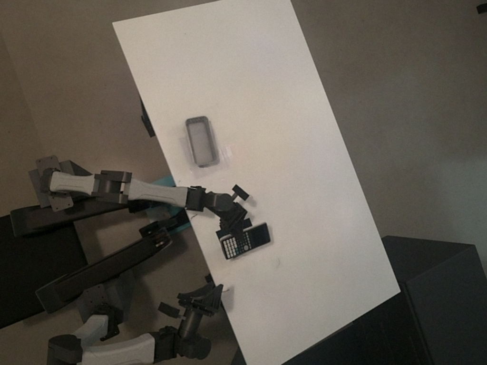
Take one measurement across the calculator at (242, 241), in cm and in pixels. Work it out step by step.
True size: about 18.6 cm
Edge pixels: (222, 249), (269, 232)
Apparent size = sqrt((269 - 222)^2 + (249 - 232)^2) = 50 px
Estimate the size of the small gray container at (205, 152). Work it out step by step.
True size: about 18.8 cm
Edge pixels: (195, 116), (206, 163)
Apparent size = sqrt((206 - 195)^2 + (163 - 116)^2) = 48 px
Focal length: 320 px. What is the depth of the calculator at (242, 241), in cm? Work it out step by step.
Depth = focal length * true size / apparent size = 320 * 18.6 / 50 = 119.0 cm
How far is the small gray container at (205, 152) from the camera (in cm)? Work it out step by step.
Depth = focal length * true size / apparent size = 320 * 18.8 / 48 = 125.3 cm
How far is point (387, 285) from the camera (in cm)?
146.4
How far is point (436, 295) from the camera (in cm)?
161.1
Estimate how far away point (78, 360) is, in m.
0.746
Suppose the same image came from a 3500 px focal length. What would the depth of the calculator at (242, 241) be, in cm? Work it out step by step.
Depth = focal length * true size / apparent size = 3500 * 18.6 / 50 = 1302.0 cm
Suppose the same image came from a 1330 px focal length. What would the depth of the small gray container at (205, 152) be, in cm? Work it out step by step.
Depth = focal length * true size / apparent size = 1330 * 18.8 / 48 = 520.9 cm
